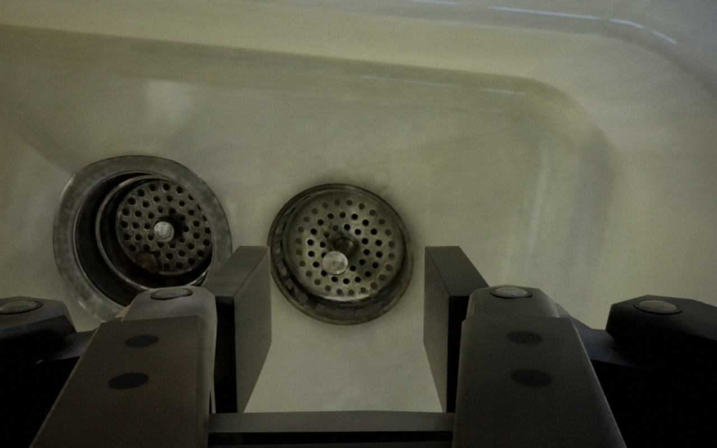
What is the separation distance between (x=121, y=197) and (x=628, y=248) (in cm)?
32.2

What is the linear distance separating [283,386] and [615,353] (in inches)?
13.49

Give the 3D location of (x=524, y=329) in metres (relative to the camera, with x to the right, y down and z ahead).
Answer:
(0.016, 0.010, 0.062)

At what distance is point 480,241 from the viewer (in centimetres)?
37.1

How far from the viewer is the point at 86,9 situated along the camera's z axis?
260 mm

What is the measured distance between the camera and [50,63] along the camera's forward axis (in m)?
0.369

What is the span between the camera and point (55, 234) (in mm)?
398

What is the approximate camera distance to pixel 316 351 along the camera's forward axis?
0.398 metres

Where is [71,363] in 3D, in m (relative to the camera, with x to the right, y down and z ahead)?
(-0.038, 0.018, 0.084)

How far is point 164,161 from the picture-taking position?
0.383m

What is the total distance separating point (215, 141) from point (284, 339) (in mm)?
129

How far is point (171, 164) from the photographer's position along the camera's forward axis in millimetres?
383

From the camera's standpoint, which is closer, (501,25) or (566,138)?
(501,25)

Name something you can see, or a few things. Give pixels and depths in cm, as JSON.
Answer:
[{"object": "sink strainer", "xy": [340, 261], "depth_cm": 34.1}]

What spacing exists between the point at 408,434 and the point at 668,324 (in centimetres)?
3.7

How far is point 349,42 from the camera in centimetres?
27.0

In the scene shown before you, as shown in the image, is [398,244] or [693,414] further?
[398,244]

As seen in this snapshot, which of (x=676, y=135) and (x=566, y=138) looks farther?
(x=566, y=138)
